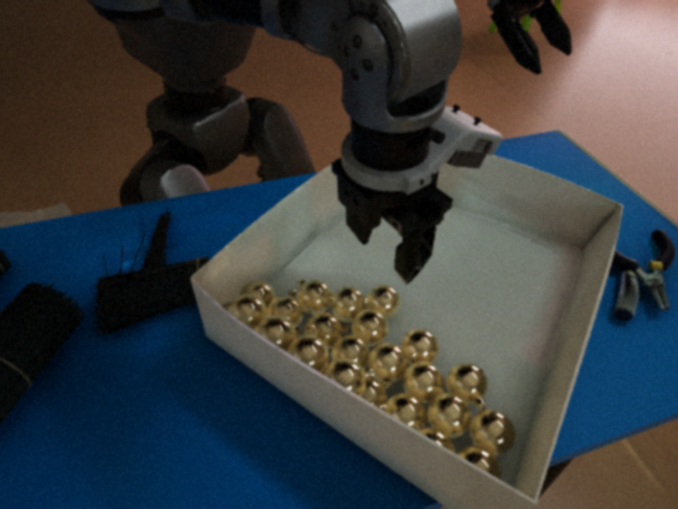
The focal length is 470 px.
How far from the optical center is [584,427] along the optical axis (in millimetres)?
356

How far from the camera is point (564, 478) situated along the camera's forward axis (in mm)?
1035

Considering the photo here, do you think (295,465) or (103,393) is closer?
(295,465)

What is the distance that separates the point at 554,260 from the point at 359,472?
289mm

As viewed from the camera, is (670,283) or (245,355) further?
(670,283)

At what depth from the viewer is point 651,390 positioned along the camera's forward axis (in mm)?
378

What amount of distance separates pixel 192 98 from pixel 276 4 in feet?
1.473

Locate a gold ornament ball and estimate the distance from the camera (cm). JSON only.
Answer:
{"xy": [390, 297], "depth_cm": 40.5}

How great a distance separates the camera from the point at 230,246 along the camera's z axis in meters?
0.392

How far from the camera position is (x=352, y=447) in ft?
1.136

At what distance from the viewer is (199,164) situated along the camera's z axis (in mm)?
705

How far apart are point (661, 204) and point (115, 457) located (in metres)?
1.950

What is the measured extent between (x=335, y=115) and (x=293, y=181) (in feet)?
5.520

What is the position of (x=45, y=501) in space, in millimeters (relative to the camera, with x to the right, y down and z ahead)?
(-197, 166, 322)

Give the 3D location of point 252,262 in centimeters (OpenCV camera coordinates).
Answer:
(-7.8, 0.7, 42.7)

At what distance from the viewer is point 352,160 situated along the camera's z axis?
11.46 inches

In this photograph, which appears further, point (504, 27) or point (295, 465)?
point (504, 27)

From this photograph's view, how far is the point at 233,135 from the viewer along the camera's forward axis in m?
0.723
